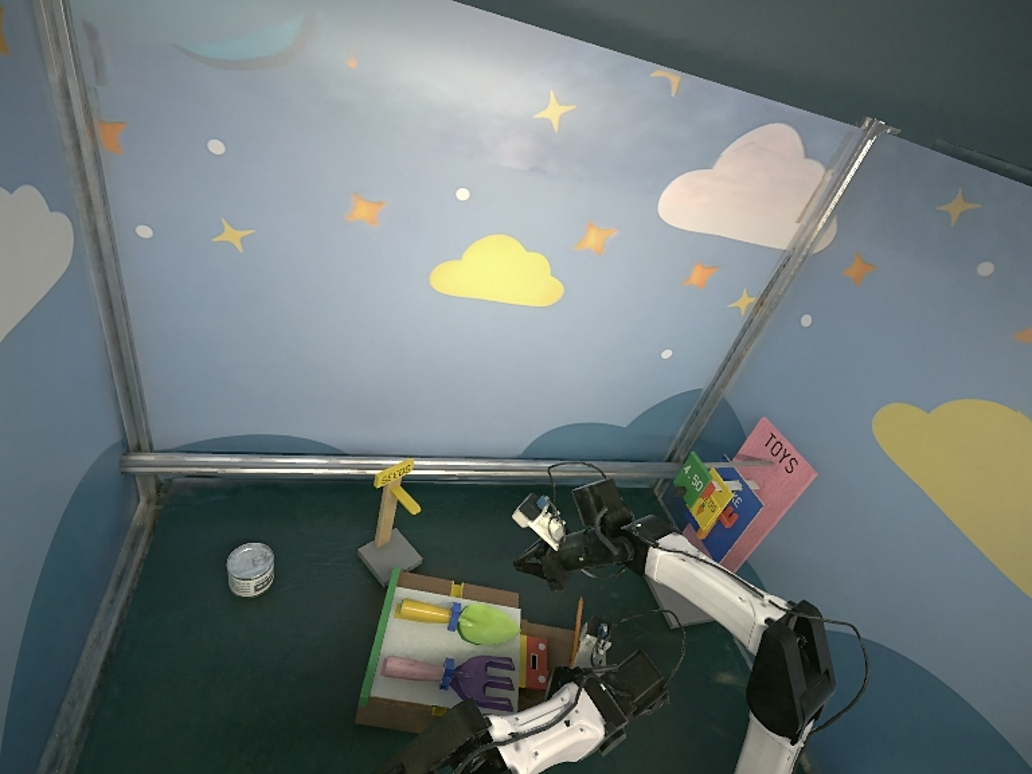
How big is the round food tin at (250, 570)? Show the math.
Physical size: about 9.3 cm
Edges: (250, 542), (250, 597)
Size in pixels = 597 - 542 = 55 px
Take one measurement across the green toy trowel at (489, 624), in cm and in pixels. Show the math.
Physical size: about 6.8 cm
Edges: (479, 644), (497, 610)
Size in pixels = sqrt((497 - 479)^2 + (644 - 610)^2) = 38 px
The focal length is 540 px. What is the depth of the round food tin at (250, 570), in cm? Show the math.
Depth = focal length * physical size / size in pixels = 540 * 9.3 / 55 = 91.3 cm
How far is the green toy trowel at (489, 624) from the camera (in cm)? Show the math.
Depth = focal length * physical size / size in pixels = 540 * 6.8 / 38 = 96.6 cm
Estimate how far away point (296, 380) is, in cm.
103.3
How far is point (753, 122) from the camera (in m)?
0.905
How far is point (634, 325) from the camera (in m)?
1.139
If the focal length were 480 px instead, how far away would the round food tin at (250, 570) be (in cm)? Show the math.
Depth = focal length * physical size / size in pixels = 480 * 9.3 / 55 = 81.2 cm
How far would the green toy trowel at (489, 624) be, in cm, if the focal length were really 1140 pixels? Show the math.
Depth = focal length * physical size / size in pixels = 1140 * 6.8 / 38 = 204.0 cm
